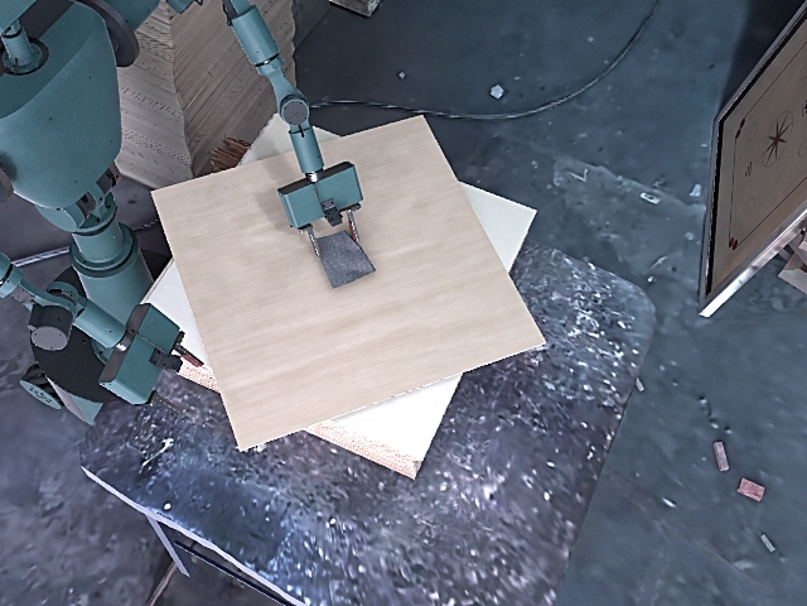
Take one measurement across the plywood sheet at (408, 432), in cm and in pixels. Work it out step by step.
True span ≈ 12.7 cm
Edge pixels: (396, 396), (418, 459)
Apparent span = sqrt((418 - 396)^2 + (459 - 396)^2) = 67 px
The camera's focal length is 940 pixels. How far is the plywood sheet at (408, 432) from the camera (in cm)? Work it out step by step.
Distance from the camera = focal length * true span / apparent span = 940 * 12.7 / 67 = 178.2 cm
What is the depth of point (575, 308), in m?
1.964
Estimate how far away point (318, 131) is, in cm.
207.8
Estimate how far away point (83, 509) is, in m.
2.570
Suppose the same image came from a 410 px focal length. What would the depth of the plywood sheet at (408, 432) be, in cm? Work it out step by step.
Distance from the camera = focal length * true span / apparent span = 410 * 12.7 / 67 = 77.7 cm
